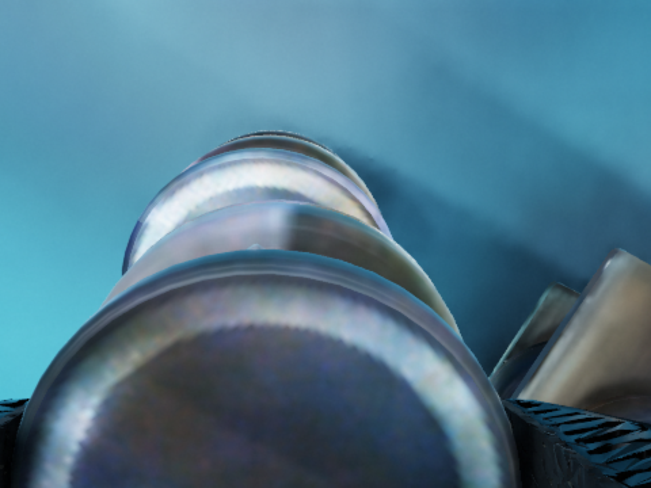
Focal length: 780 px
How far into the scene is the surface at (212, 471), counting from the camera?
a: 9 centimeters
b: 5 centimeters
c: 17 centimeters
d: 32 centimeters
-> a: 9 centimeters
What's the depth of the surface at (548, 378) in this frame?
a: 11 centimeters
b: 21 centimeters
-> b: 21 centimeters
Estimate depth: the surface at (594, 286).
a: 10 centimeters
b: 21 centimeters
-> b: 21 centimeters
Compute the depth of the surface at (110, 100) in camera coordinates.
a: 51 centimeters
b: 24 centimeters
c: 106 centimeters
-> b: 24 centimeters
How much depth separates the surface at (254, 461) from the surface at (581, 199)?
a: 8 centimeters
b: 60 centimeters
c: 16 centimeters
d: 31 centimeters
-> c: 16 centimeters
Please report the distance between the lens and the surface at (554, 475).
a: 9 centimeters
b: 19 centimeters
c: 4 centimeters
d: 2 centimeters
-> a: 9 centimeters
